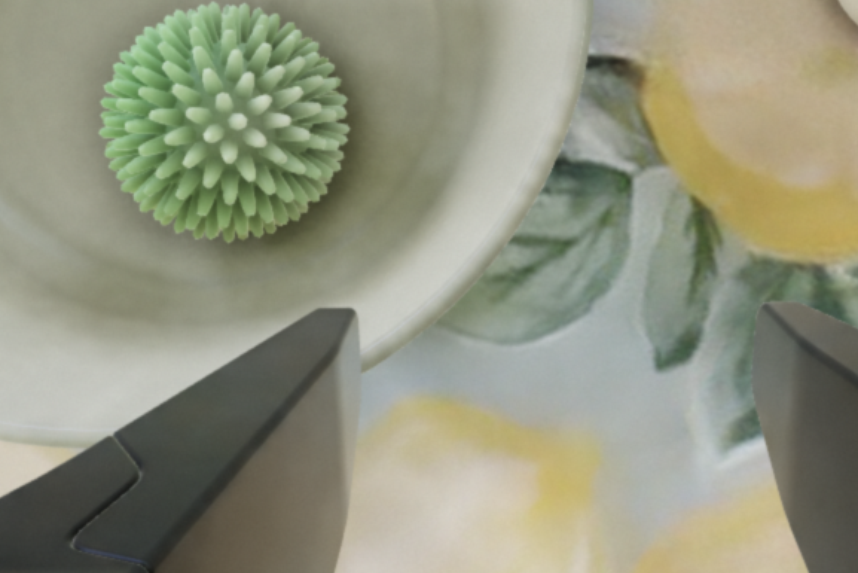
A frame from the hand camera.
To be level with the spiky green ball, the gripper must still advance 2.9 in.
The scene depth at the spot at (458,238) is 6.7 in.
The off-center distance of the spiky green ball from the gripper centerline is 2.3 in left.
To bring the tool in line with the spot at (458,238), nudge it left.
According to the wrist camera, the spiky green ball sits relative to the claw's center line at 0.1 in up.
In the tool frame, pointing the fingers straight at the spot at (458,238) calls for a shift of 0.5 in left and 0.5 in down.
